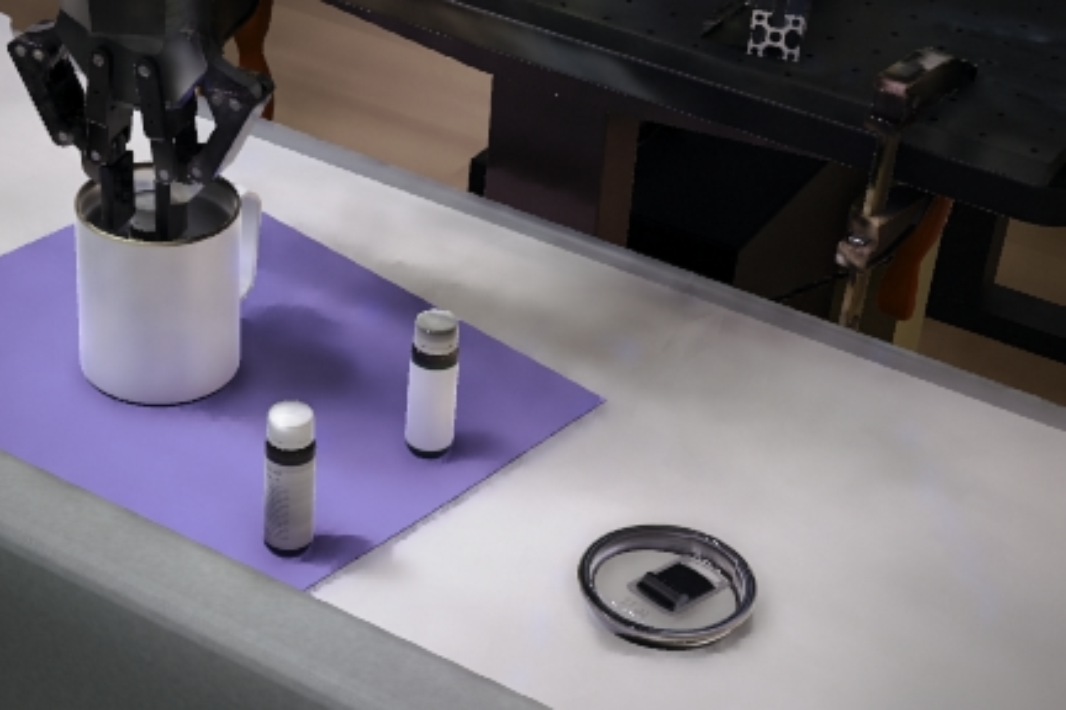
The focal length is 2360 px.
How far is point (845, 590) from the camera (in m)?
1.14
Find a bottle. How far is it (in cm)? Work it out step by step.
Position in the image: (425, 427)
Opposite edges: (407, 399), (456, 403)
Apparent size = sqrt((456 - 407)^2 + (403 - 399)^2) = 49 px
True size: about 2.4 cm
Depth = focal length * true size / apparent size = 2360 * 2.4 / 49 = 115.6 cm
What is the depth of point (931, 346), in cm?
264.8
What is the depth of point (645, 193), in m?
1.89
